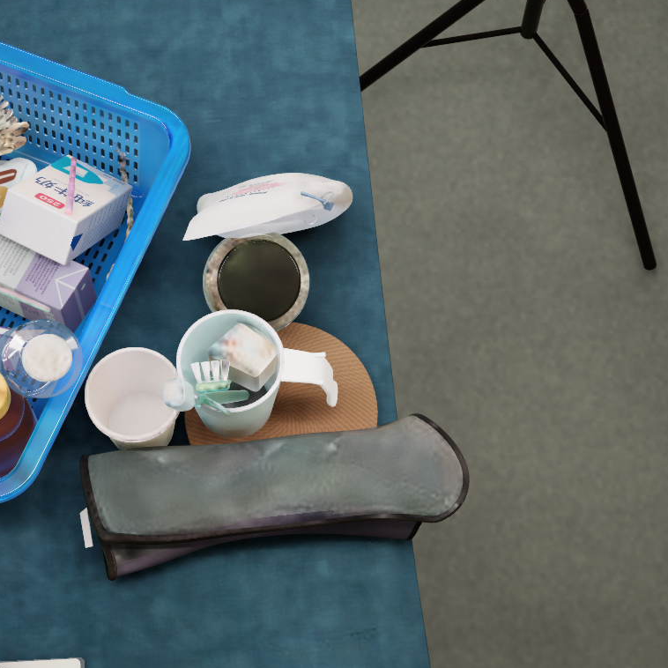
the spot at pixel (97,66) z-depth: 1.4m
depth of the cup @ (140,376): 1.3m
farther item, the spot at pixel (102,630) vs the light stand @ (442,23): The light stand @ (442,23)
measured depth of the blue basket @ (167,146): 1.3m
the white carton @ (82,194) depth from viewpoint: 1.3m
